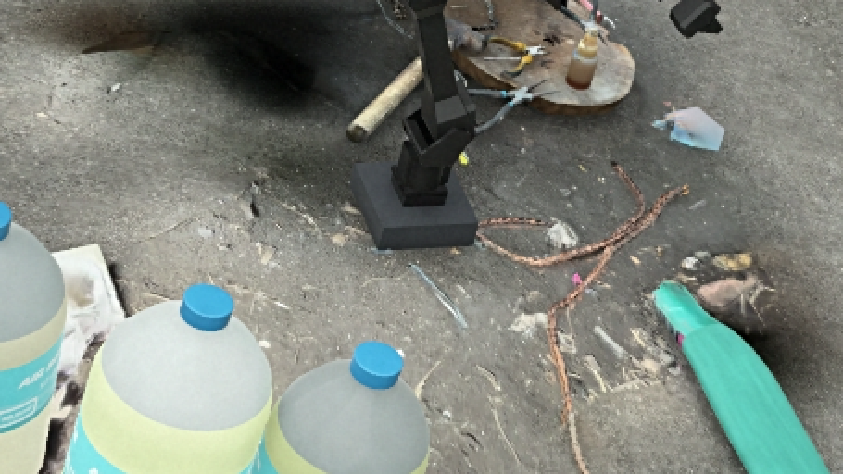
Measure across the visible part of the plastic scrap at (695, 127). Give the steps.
True span ~ 9.4 cm
Edges: (667, 113), (721, 140)
Span in pixels = sqrt((721 - 667)**2 + (140 - 113)**2) = 60 px
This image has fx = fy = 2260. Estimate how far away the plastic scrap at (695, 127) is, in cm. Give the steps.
Distance = focal length * true span / span in pixels = 2260 * 9.4 / 60 = 354.1 cm
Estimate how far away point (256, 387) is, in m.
2.36
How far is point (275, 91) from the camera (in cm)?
326.7
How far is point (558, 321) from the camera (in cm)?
306.8
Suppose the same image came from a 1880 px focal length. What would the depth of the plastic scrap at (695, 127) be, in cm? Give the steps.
Distance = focal length * true span / span in pixels = 1880 * 9.4 / 60 = 294.5 cm
